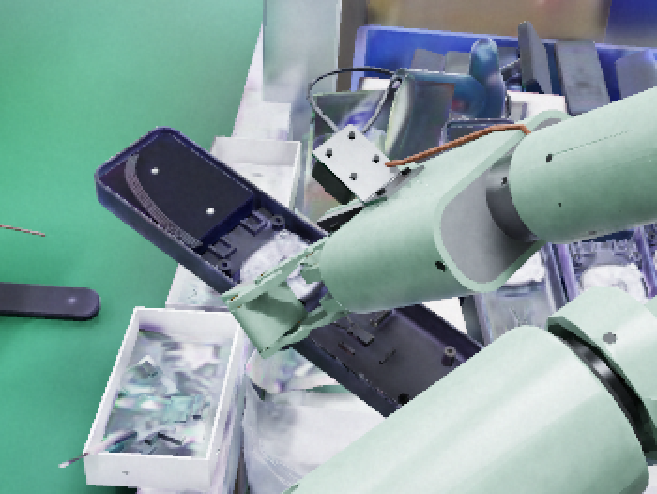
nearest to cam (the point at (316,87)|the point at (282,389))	The point at (282,389)
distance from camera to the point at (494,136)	0.508 m
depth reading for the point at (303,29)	1.083 m
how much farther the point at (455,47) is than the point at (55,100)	0.882 m
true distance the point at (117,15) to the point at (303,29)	0.324 m
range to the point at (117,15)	1.323 m
